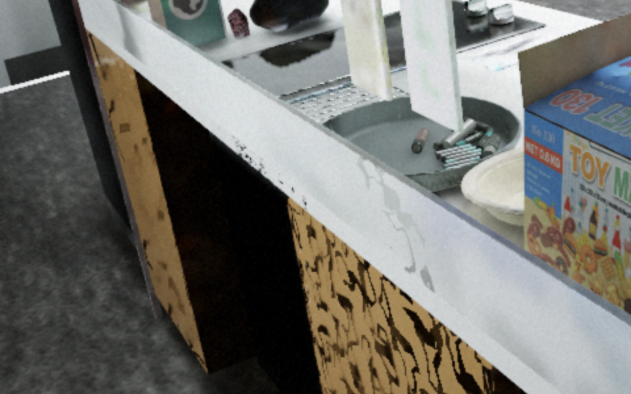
Q: Depth check: which is nearer the camera, point (496, 20) or point (548, 225)?
A: Point (548, 225) is in front.
Q: Work out how far point (120, 41) is from the black bag seen at (303, 1).
A: 0.4 m
Q: how much deeper in the frame is the black bag seen at (303, 1) than point (310, 181)
A: It's 0.7 m farther away.
Q: Depth estimate for point (120, 41), please.
A: The depth is 1.9 m.
